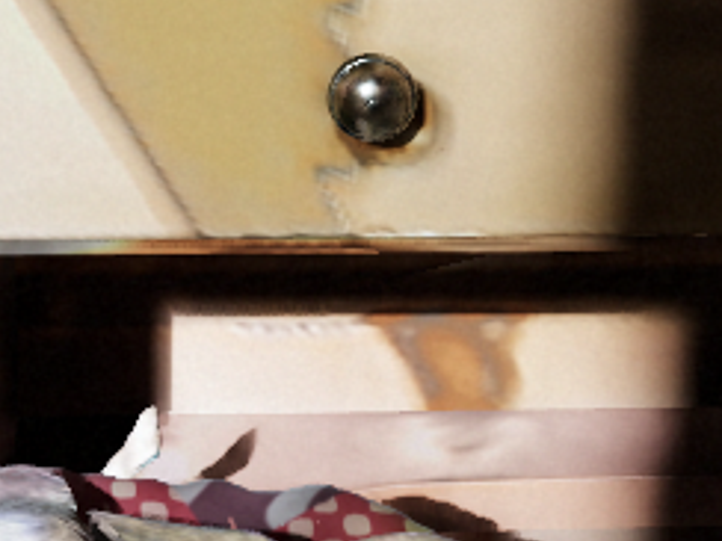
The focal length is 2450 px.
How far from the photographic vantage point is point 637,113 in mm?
582

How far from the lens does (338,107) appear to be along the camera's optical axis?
56.0 centimetres

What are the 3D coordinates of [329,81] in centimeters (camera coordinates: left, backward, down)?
(0.7, -56.2, -4.4)

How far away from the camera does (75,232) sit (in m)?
0.582

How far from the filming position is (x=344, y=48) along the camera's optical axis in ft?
1.866

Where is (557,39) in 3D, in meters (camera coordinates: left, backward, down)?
(-0.046, -0.573, -0.054)

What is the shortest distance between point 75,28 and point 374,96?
7.1 centimetres

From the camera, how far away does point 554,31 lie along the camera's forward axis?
57.2cm

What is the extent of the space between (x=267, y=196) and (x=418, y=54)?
5.0 centimetres

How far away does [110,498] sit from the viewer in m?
0.623

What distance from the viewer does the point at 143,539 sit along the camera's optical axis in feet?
1.867

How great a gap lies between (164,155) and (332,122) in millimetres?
40

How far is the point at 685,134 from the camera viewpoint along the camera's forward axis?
585mm

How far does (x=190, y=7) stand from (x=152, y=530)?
0.122 meters
